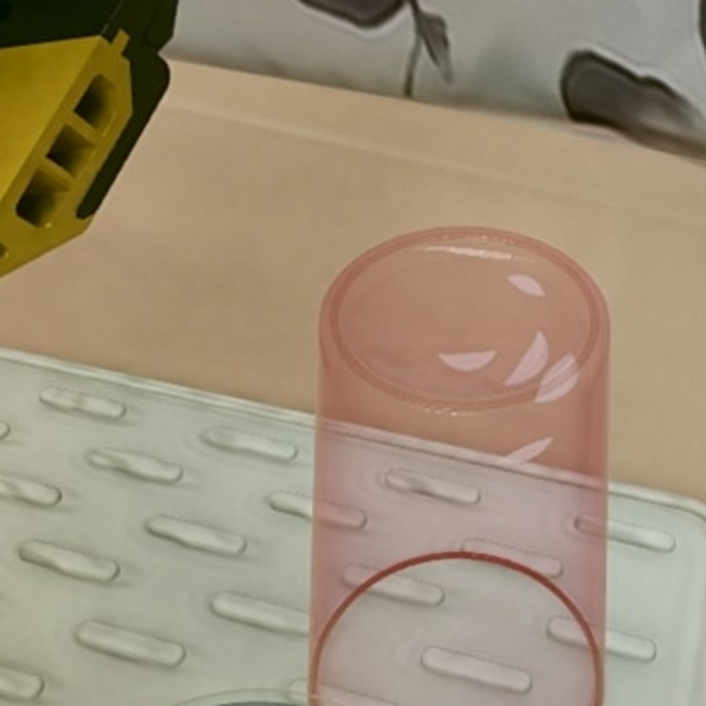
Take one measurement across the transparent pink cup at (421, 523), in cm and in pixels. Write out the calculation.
Actual span ≈ 7.0 cm
Opposite edges: (312, 521), (608, 528)
Span in the image = √((608 − 312)² + (528 − 521)²) = 296 px
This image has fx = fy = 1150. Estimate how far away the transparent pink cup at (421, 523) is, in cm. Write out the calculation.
Distance = focal length × actual span / span in the image = 1150 × 7.0 / 296 = 27.2 cm
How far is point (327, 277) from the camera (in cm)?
48.8
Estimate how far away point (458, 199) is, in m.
0.540
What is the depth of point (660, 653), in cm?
34.7
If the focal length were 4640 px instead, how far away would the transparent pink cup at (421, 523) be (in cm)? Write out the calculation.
Distance = focal length × actual span / span in the image = 4640 × 7.0 / 296 = 109.7 cm
